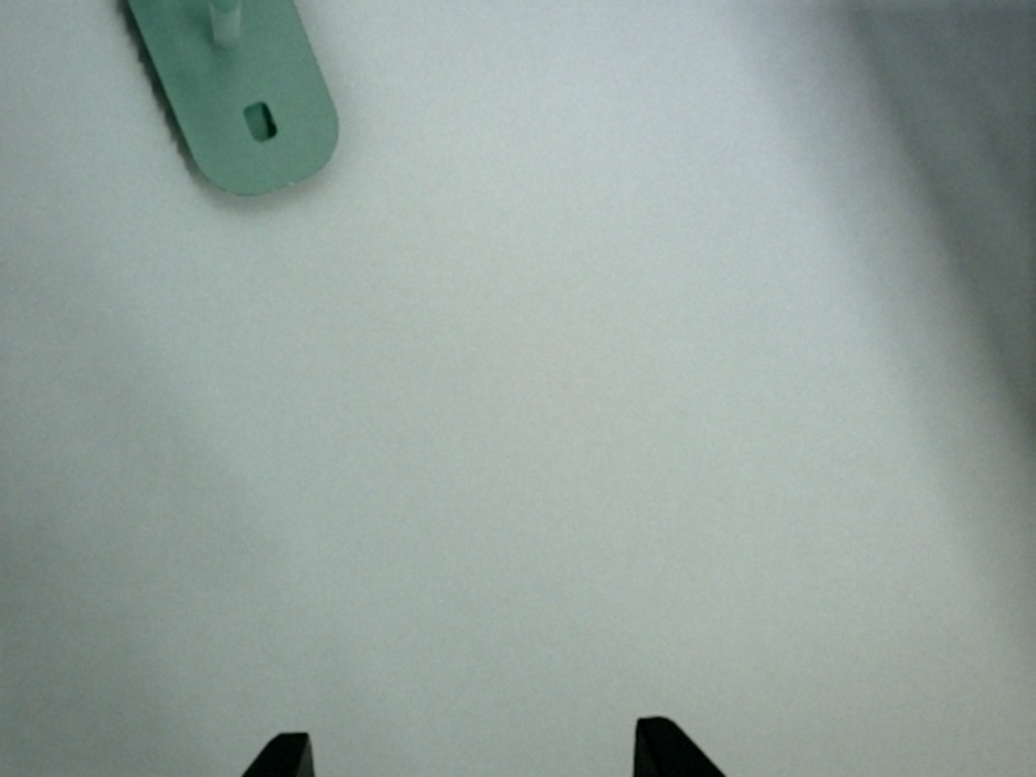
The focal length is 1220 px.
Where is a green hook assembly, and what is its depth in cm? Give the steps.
Pixel: (204, 57)
Endpoints: (171, 107), (312, 51)
Size in pixels = sqrt((312 - 171)^2 + (107 - 51)^2) = 152 px
Real size ≈ 2.3 cm
Depth = focal length * real size / size in pixels = 1220 * 2.3 / 152 = 18.5 cm
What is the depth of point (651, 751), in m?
0.097
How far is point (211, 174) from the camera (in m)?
0.185
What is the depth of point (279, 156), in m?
0.187
